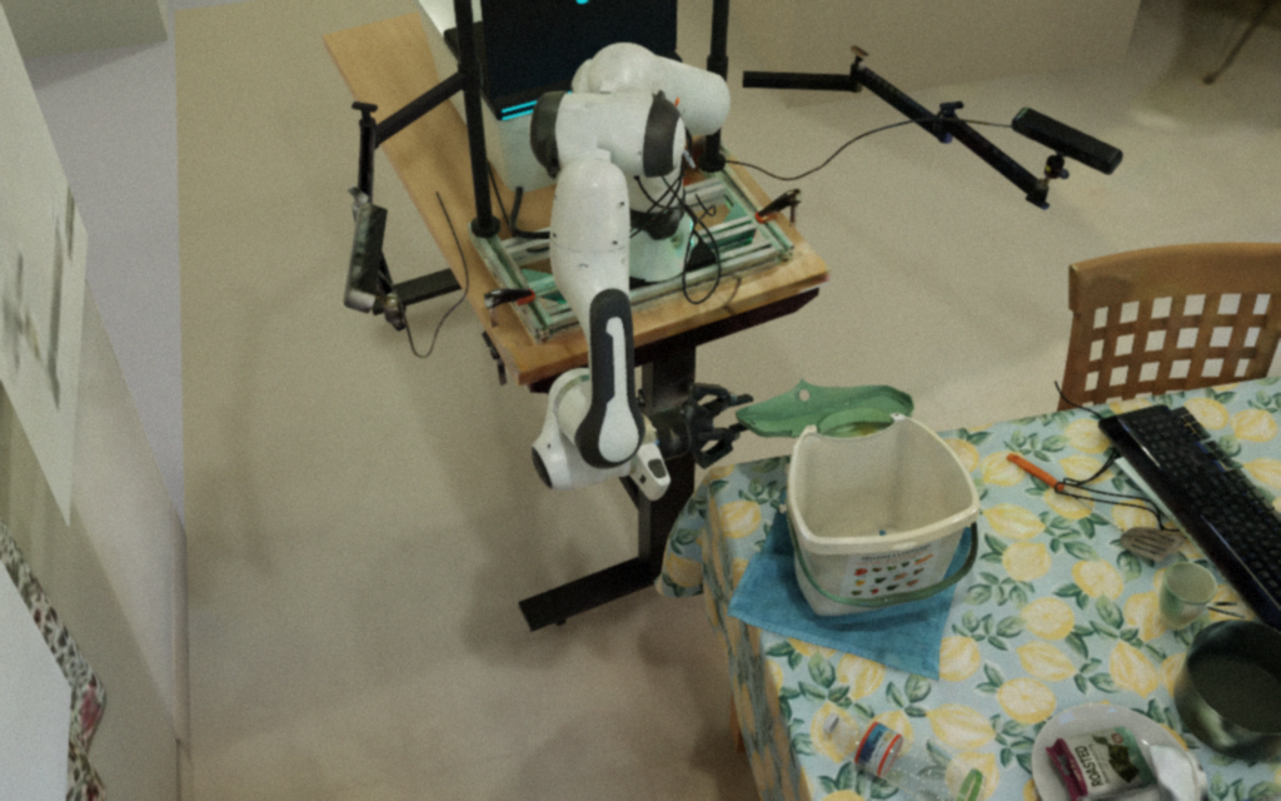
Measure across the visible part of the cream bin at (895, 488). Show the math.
Physical size ≈ 27.1 cm
Opposite edges: (786, 517), (955, 454)
Apparent size = √((955 - 786)² + (517 - 454)²) = 180 px
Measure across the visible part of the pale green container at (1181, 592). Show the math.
Physical size ≈ 10.6 cm
Opposite edges: (1174, 630), (1196, 564)
Apparent size = √((1196 - 1174)² + (630 - 564)²) = 70 px
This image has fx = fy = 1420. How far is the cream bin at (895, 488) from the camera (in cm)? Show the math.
Distance = focal length · physical size / apparent size = 1420 · 27.1 / 180 = 213.8 cm
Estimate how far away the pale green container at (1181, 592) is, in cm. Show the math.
Distance = focal length · physical size / apparent size = 1420 · 10.6 / 70 = 215.0 cm
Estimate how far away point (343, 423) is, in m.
3.409
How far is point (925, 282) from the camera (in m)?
3.755
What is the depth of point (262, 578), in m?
3.092
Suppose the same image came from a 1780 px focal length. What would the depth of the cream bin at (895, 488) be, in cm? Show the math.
Distance = focal length · physical size / apparent size = 1780 · 27.1 / 180 = 268.0 cm
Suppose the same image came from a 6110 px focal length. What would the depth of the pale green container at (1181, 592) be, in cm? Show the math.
Distance = focal length · physical size / apparent size = 6110 · 10.6 / 70 = 925.2 cm
